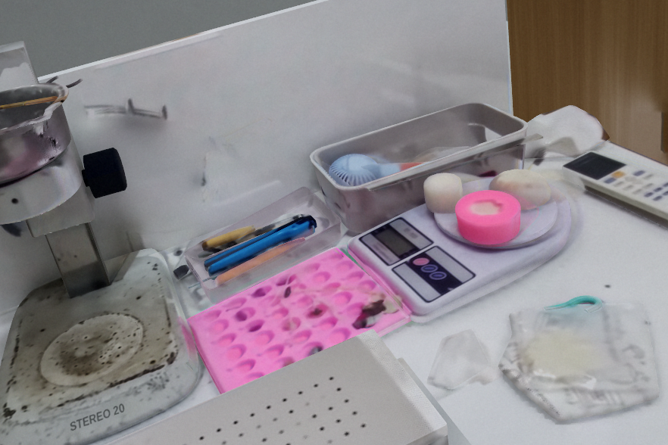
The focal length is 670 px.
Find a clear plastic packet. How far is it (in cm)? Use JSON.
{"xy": [610, 366], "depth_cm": 52.3}
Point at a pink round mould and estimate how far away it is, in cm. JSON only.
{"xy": [488, 213], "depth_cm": 66.6}
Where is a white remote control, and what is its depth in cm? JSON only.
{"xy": [604, 174], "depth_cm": 75.3}
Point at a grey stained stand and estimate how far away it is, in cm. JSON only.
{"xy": [117, 344], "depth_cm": 63.1}
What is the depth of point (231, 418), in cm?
36.8
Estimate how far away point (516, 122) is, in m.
0.81
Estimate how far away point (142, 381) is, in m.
0.58
